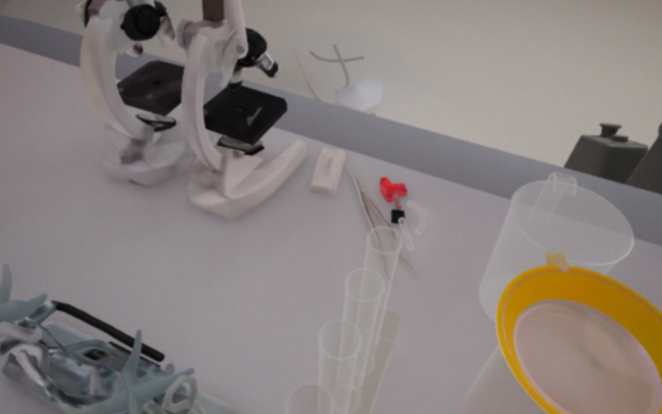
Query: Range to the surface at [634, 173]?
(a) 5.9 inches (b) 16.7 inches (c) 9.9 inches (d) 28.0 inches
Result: d
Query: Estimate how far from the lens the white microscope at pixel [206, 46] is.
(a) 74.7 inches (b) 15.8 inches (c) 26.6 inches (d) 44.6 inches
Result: b
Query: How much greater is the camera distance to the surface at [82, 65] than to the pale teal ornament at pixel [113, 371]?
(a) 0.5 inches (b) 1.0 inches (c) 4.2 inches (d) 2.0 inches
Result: c
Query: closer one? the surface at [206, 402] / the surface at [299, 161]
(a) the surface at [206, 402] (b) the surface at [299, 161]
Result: a
